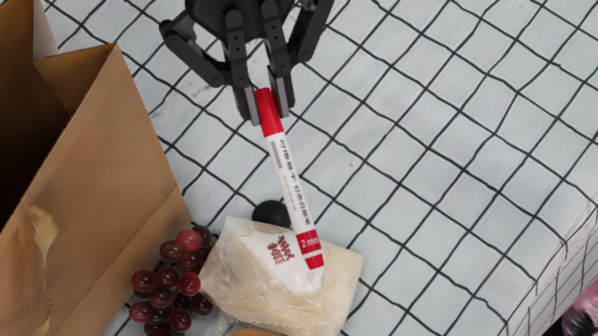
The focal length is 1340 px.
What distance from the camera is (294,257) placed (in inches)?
44.94

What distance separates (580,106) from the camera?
4.098 feet

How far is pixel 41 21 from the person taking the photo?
3.333ft

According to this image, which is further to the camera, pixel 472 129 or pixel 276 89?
pixel 472 129

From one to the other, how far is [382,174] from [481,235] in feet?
0.349

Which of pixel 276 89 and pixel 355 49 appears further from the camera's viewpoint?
pixel 355 49

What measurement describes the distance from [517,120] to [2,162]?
471mm

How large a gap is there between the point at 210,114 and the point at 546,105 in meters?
0.314

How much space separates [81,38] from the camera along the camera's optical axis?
1.283 meters

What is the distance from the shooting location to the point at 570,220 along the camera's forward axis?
120.2 cm

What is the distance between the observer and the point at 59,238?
3.349ft

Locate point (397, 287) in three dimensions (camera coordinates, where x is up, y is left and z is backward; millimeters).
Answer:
(-106, -87, -1174)

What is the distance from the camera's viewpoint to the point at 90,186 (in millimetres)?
1027

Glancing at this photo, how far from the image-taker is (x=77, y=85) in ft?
3.327

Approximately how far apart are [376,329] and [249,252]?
0.425 ft

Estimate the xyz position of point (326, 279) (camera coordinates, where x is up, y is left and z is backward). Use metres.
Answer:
(-0.095, -0.024, -1.141)

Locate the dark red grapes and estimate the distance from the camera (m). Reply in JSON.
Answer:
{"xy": [171, 321], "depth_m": 1.118}
